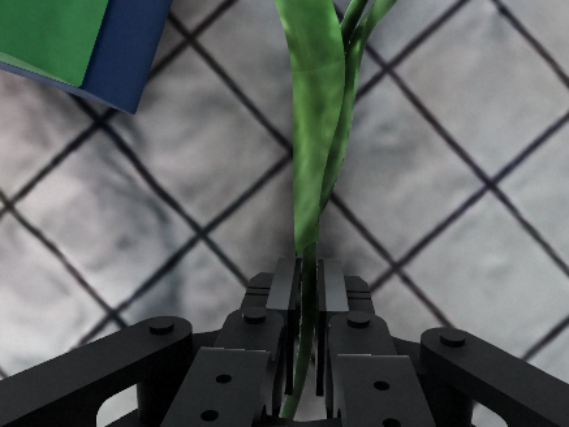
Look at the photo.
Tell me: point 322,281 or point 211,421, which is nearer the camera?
point 211,421
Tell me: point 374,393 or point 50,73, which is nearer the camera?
point 374,393
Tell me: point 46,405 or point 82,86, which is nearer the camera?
point 46,405
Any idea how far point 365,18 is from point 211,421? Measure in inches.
4.8
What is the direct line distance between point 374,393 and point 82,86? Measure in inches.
3.9
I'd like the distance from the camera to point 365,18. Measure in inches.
6.1
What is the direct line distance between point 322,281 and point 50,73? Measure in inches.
3.1
